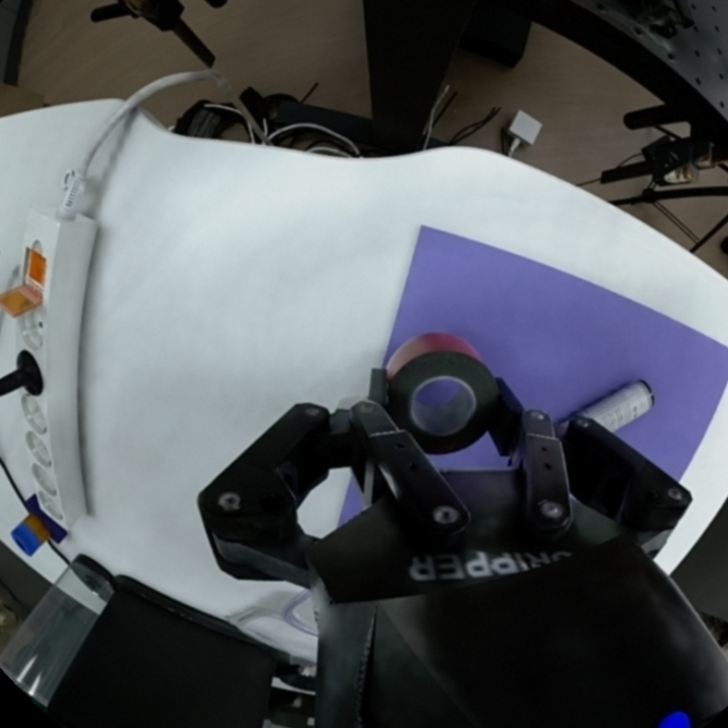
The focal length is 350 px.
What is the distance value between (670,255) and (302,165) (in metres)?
0.258

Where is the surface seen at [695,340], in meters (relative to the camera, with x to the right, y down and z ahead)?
(0.265, -0.012, 0.190)

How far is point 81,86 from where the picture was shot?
702mm

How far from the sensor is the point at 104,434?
249 mm

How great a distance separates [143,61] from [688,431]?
1578 mm

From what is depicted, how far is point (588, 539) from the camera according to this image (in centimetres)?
6.4

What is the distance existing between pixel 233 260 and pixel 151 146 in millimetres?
105

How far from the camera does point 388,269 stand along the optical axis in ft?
0.628

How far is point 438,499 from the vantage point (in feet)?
0.241

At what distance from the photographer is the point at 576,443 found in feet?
0.362

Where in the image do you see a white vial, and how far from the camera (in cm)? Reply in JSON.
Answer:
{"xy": [635, 403], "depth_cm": 18.6}

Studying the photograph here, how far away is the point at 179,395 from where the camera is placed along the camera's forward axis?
8.98 inches

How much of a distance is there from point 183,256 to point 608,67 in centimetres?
131.3

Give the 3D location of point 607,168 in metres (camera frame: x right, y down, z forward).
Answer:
(0.731, -0.575, 0.748)

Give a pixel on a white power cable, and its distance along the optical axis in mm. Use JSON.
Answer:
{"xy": [212, 75], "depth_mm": 196}

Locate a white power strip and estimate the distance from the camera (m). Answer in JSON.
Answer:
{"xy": [47, 267], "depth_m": 0.160}

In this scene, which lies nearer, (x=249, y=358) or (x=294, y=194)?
(x=294, y=194)

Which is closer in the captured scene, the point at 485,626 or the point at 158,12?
the point at 485,626

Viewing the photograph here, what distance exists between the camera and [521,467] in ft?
0.327
